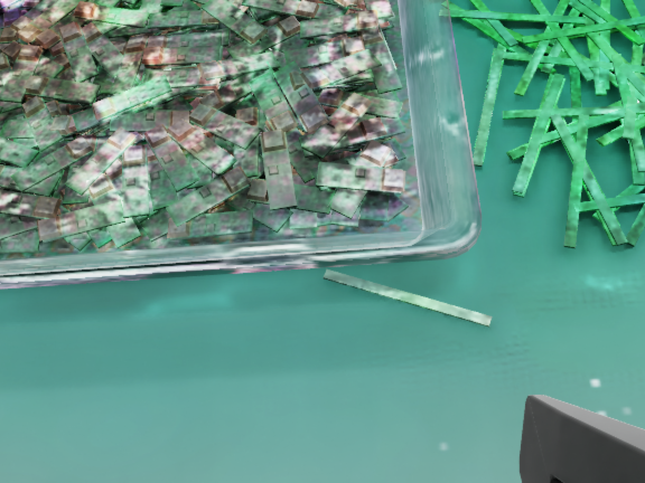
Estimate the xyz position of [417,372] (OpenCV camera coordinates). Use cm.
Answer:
(3.2, 4.5, 28.3)

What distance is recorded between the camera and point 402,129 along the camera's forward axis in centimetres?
32.0

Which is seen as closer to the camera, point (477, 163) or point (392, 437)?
point (392, 437)

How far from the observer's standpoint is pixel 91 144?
33.0 cm

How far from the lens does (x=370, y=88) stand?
344 millimetres

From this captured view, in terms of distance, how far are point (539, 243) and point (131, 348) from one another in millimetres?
154

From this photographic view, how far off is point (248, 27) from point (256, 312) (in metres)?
0.127

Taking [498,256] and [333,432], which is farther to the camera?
[498,256]

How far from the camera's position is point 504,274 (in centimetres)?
30.0

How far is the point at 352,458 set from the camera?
269 mm

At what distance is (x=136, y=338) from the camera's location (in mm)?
300

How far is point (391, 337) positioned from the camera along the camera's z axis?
0.291m

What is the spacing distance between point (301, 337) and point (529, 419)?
0.550 feet

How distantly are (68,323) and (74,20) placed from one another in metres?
0.145

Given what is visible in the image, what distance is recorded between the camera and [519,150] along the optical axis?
325mm

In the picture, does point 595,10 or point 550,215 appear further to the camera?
point 595,10

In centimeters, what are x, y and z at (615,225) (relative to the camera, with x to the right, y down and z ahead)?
(10.5, -0.6, 30.0)
